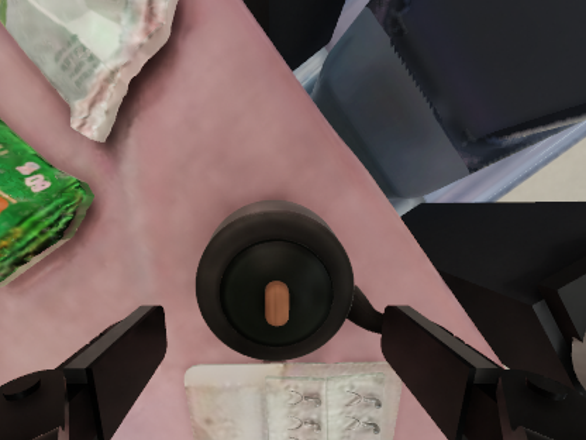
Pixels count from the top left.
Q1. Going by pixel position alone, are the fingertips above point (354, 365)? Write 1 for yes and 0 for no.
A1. 1

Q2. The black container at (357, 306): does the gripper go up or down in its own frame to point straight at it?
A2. Down

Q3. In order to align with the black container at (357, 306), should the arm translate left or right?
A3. Right

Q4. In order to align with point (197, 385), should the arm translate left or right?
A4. Left

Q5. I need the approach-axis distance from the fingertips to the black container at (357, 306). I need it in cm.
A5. Around 3.7 cm

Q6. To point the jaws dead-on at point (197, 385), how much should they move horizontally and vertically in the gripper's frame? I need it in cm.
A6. 6.1 cm left; 10.3 cm down

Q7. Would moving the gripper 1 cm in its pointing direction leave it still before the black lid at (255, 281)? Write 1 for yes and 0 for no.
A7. 1

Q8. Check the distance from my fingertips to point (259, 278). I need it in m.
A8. Around 0.024 m

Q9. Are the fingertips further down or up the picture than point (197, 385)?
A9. Up

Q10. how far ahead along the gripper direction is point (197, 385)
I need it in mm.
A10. Around 81 mm

